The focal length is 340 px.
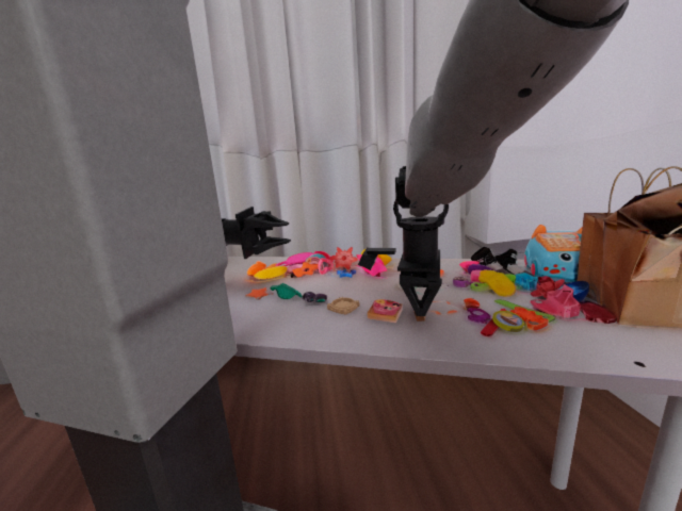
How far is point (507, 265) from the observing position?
2.545 ft

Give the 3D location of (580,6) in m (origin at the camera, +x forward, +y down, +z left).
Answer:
(0.208, -0.154, -0.148)

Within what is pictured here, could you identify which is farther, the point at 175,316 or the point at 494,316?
the point at 494,316

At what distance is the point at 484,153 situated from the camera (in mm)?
369

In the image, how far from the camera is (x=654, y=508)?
542mm

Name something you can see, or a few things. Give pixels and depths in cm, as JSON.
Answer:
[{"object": "brown paper bag", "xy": [589, 275], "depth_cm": 63.3}, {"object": "round printed disk", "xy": [500, 317], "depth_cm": 56.9}, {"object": "pink plastic toy", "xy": [566, 300], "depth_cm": 57.8}]

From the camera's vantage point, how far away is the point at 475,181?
0.416 metres

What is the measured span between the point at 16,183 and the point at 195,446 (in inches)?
12.82

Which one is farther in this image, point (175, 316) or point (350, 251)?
point (350, 251)

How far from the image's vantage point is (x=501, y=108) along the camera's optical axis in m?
0.285

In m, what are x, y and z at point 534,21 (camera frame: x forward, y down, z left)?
(0.222, -0.154, -0.127)

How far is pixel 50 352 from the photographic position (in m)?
0.303

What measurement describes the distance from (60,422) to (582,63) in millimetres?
556

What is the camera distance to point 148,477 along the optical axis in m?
0.349

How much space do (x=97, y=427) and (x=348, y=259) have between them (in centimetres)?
65.2

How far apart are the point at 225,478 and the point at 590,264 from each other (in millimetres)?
706

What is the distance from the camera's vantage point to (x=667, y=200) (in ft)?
1.527

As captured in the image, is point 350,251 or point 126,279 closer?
point 126,279
